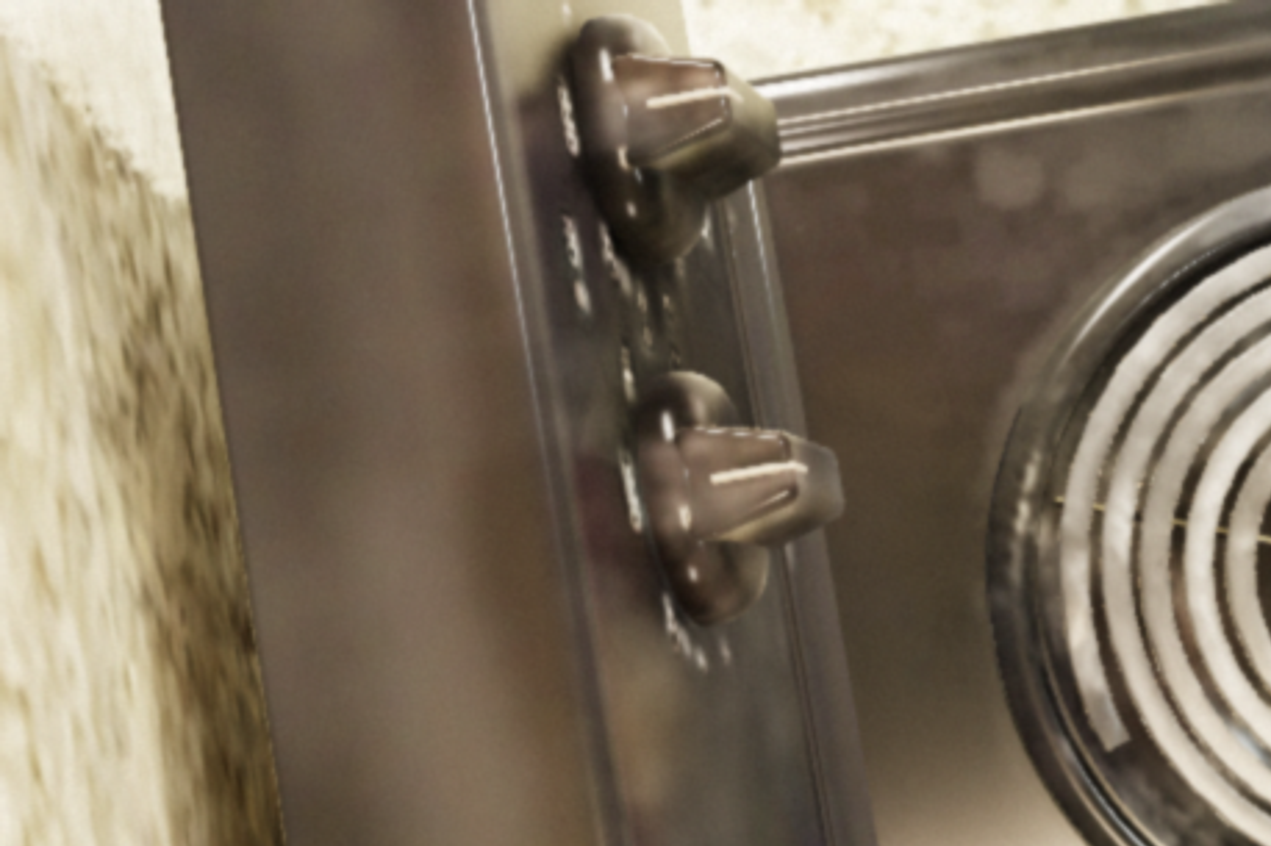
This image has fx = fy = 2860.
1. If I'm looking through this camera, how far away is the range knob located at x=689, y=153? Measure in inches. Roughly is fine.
That's 22 inches.
